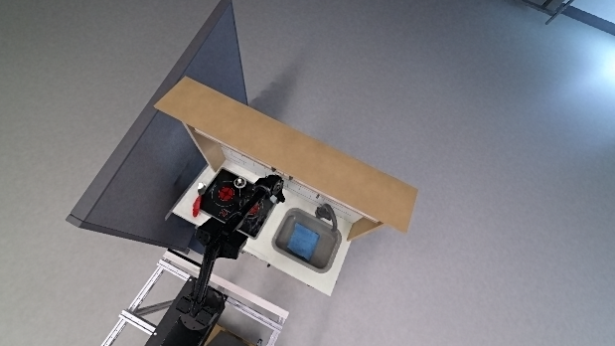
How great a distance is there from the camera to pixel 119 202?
694 mm

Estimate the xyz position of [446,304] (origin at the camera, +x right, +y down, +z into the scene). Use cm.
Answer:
(83.0, 78.5, 134.5)

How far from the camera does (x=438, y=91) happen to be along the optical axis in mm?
2081

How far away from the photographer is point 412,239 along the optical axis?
4.858ft

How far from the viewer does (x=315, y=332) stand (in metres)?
1.20

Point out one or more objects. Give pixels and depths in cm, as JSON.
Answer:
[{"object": "blue cloth", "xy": [301, 241], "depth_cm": 92.4}]

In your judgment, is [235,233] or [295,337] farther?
[295,337]

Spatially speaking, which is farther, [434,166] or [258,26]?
[258,26]

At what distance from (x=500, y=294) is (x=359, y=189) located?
1.59 m

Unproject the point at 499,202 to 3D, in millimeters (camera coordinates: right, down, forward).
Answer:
(1435, 219, 1685)

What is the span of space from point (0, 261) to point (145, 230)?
1.01 meters

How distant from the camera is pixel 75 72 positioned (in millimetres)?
1649

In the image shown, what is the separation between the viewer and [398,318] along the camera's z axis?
1.28m

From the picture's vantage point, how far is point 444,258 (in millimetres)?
1458

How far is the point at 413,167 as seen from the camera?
1.71 m

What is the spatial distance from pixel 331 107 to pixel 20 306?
2.10 metres

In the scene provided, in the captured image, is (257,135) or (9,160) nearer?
(257,135)

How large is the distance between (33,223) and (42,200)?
5.09 inches
